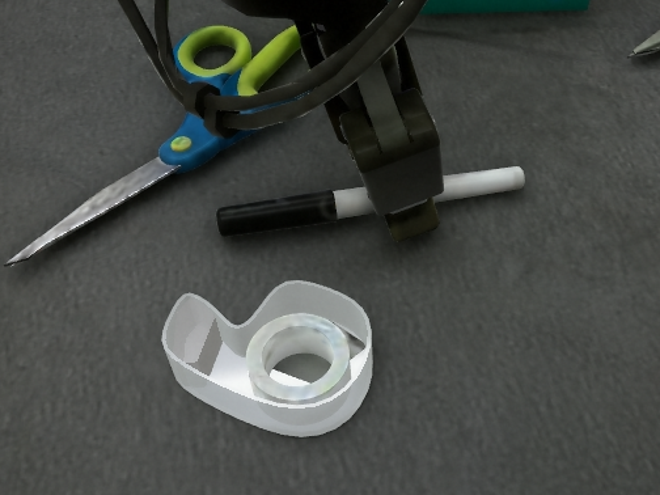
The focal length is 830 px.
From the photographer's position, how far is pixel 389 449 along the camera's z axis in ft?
0.980

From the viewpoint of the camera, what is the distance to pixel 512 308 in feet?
1.097

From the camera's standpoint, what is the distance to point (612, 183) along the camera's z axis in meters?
0.375

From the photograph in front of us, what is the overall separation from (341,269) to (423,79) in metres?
0.133

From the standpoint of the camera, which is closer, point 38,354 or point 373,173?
point 373,173

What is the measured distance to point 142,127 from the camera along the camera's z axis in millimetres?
422

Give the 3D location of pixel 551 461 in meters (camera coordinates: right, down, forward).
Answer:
(0.079, 0.076, 0.291)

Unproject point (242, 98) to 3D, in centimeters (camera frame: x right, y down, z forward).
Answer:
(-2.6, -4.5, 25.2)

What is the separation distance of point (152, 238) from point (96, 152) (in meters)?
0.068

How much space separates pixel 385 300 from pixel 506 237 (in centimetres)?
6.3

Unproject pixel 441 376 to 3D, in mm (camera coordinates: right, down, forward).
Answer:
(43, 50, 317)

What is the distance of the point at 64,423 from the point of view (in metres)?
0.316

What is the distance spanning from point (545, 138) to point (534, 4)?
0.342 feet

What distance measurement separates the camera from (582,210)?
36.6cm

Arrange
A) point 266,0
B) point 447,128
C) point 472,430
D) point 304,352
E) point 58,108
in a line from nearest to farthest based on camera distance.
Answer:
1. point 266,0
2. point 472,430
3. point 304,352
4. point 447,128
5. point 58,108

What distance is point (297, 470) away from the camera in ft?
0.973

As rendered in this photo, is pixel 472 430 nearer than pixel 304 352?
Yes

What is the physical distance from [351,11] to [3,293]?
0.664 ft

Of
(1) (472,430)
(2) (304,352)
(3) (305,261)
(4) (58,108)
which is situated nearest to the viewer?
(1) (472,430)

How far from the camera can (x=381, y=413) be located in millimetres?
309

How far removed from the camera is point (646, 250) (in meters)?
0.348

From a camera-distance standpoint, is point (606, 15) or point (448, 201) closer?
point (448, 201)

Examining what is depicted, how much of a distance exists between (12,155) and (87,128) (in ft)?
0.123
